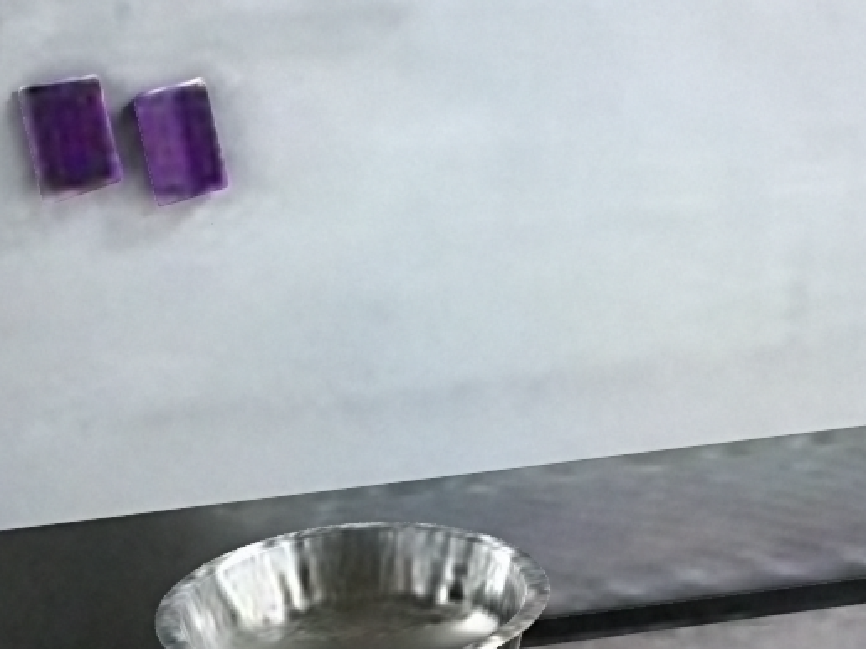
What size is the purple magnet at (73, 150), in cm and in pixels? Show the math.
True span ≈ 5.4 cm
Endpoints: (58, 78), (83, 194)
Span in the image = √((83 − 58)² + (194 − 78)²) = 119 px
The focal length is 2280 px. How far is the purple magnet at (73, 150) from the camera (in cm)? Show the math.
Depth = focal length × true span / span in the image = 2280 × 5.4 / 119 = 103.5 cm
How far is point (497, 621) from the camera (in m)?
0.769
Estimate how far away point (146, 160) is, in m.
1.055
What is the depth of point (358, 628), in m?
0.776
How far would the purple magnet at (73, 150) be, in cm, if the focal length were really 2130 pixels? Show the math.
Depth = focal length × true span / span in the image = 2130 × 5.4 / 119 = 96.7 cm
